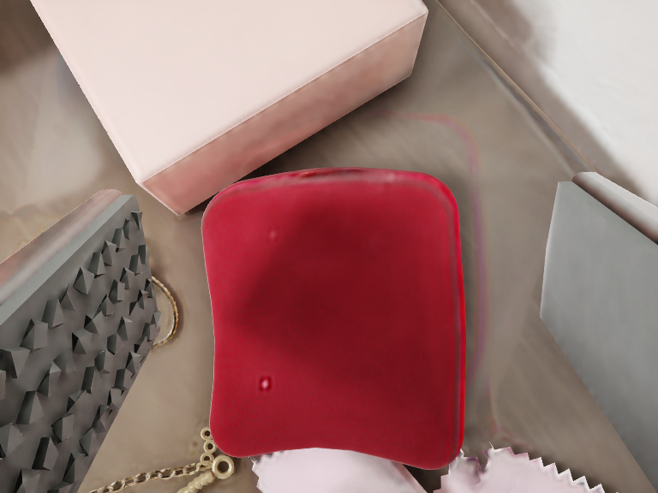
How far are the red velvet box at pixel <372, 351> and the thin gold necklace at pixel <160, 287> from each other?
0.062 meters
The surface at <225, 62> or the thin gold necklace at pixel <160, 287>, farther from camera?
the thin gold necklace at pixel <160, 287>
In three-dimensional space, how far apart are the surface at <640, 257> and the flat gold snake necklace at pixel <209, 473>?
0.108 meters
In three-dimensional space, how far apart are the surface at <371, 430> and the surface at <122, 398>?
0.048 meters
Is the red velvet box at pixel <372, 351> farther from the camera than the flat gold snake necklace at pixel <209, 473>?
no
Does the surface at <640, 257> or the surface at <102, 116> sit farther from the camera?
the surface at <102, 116>
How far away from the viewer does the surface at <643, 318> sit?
0.062 meters
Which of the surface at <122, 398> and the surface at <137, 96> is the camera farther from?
the surface at <137, 96>
